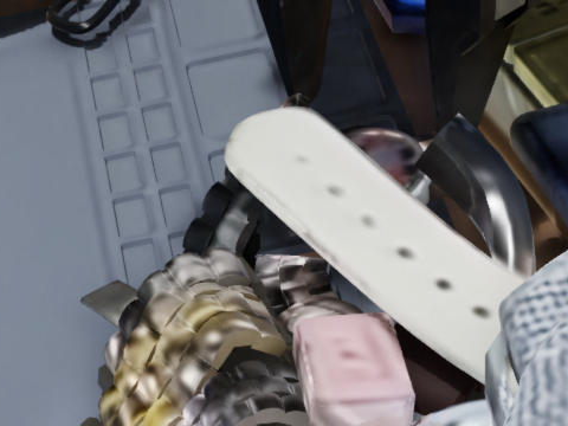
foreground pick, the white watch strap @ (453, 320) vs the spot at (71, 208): The white watch strap @ (453, 320)
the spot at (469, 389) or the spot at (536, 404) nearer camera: The spot at (536, 404)
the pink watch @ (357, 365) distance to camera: 31 cm
